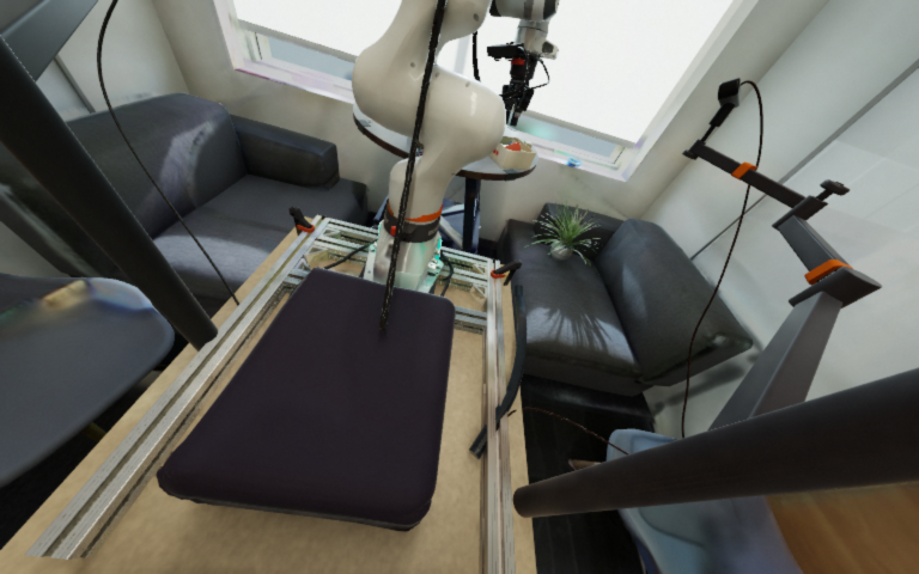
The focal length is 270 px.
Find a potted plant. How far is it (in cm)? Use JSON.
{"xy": [572, 223], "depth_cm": 167.3}
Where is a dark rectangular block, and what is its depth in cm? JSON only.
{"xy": [334, 386], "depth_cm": 34.1}
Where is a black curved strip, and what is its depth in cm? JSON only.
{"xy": [511, 396], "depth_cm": 48.8}
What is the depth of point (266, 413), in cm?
30.3
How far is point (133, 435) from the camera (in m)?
0.332
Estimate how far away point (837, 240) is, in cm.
104.7
